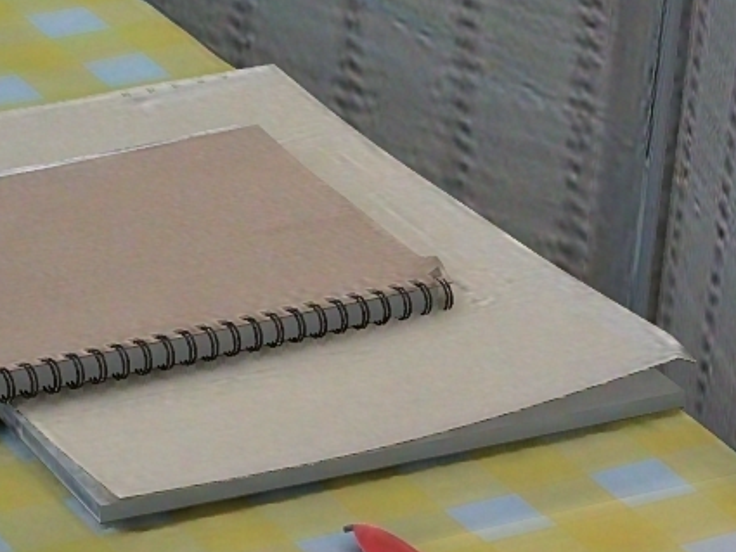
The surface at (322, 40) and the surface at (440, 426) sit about sixty-four centimetres from each other.
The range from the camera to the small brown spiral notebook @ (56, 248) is one hundred forty-five centimetres.
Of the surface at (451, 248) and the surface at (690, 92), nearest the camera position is the surface at (451, 248).
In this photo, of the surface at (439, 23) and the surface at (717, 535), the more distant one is the surface at (439, 23).
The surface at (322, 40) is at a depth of one hundred ninety-eight centimetres.
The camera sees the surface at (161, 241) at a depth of one hundred forty-six centimetres.
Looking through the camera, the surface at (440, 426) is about one hundred thirty-six centimetres away.
